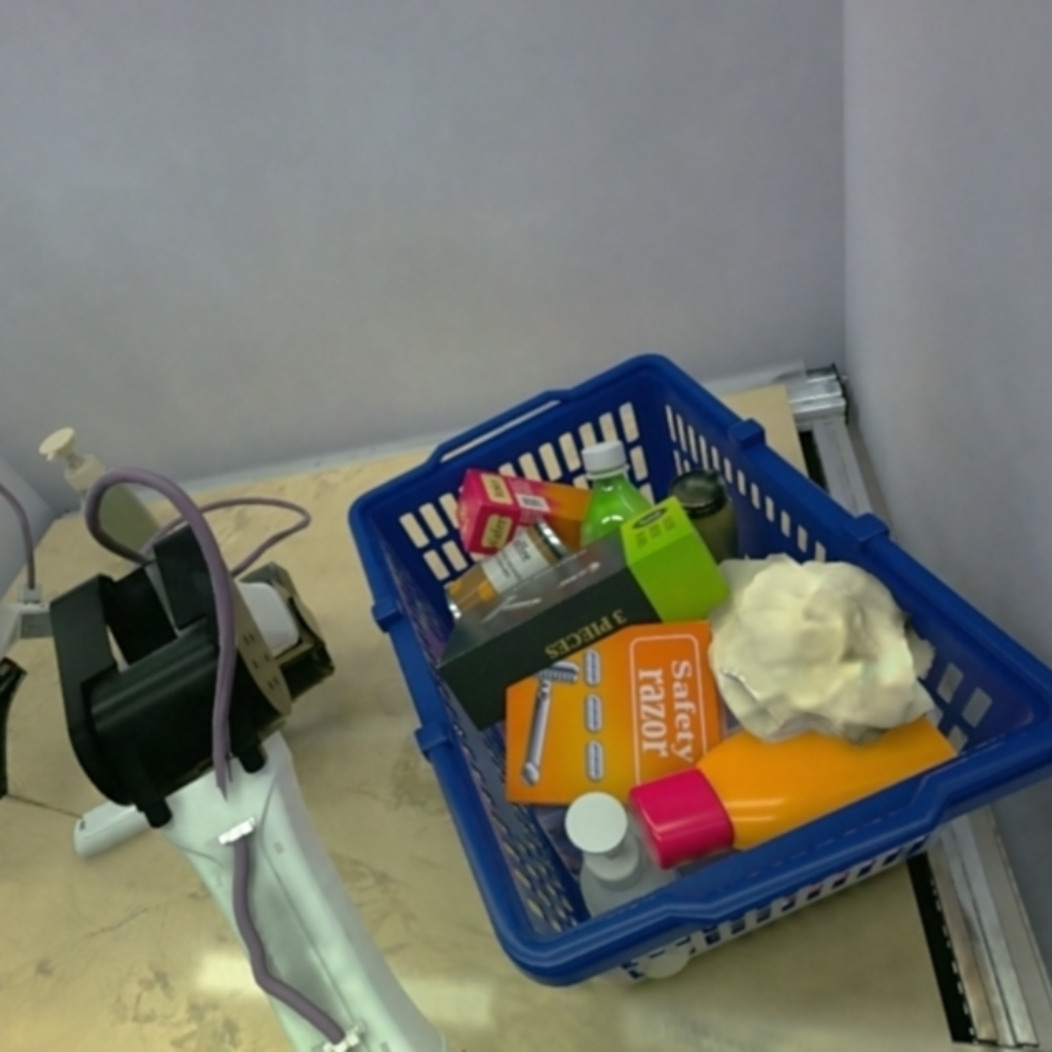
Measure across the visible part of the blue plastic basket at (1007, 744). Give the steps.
Actual size ≈ 28.9 cm
Edges: (427, 761), (898, 546)
Size in the image = √((898 − 427)² + (761 − 546)²) = 518 px
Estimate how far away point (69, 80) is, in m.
0.787
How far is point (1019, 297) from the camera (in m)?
0.369
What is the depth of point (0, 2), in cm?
74.4
